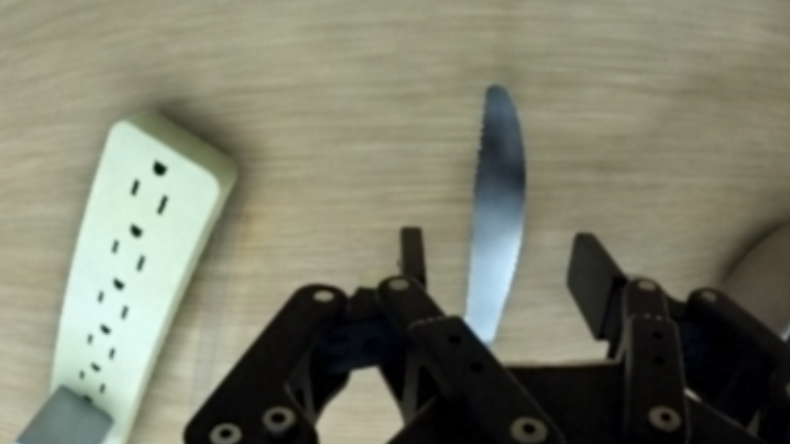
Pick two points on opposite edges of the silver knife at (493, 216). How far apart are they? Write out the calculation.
Actual span ≈ 2.0 cm
Opposite edges: (473, 215), (523, 218)
Span in the image = sqrt((523 - 473)^2 + (218 - 215)^2) = 50 px
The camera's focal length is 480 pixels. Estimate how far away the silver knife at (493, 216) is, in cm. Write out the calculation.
Depth = focal length * actual span / span in the image = 480 * 2.0 / 50 = 19.2 cm
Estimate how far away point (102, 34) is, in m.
0.161
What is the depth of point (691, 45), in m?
0.155
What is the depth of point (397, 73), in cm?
16.6
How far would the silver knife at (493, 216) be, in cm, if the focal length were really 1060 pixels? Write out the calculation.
Depth = focal length * actual span / span in the image = 1060 * 2.0 / 50 = 42.4 cm
